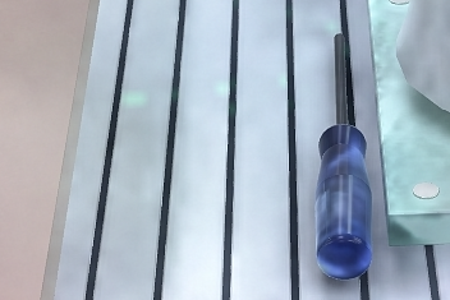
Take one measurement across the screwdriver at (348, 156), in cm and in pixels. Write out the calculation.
Real size ≈ 2.1 cm
Edges: (319, 156), (365, 156)
Size in pixels = 365 − 319 = 46 px
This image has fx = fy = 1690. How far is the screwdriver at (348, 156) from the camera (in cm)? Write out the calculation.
Depth = focal length × real size ÷ size in pixels = 1690 × 2.1 ÷ 46 = 77.2 cm
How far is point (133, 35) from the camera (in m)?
0.924
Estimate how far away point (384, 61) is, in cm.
85.1
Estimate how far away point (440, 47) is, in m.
0.774
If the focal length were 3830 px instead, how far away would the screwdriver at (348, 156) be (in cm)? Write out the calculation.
Depth = focal length × real size ÷ size in pixels = 3830 × 2.1 ÷ 46 = 174.8 cm
